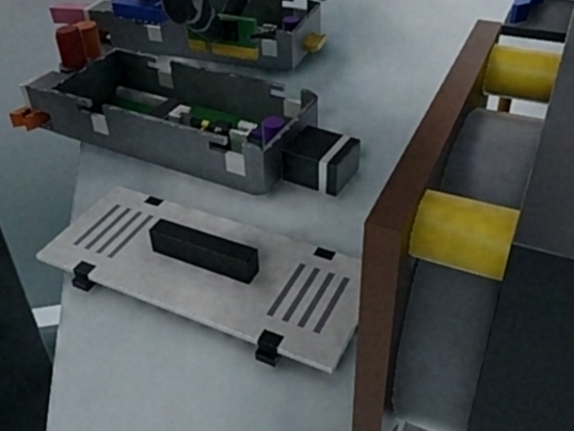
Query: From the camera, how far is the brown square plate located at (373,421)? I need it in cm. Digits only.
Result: 17.0
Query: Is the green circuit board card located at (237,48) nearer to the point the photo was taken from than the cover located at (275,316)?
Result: No
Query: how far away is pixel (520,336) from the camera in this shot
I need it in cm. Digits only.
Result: 13.6
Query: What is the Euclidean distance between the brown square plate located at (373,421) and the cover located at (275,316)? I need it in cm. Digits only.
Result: 9.7
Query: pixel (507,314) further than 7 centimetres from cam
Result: Yes
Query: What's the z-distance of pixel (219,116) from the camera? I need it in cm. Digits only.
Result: 40.2
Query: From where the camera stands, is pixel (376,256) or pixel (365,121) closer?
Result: pixel (376,256)
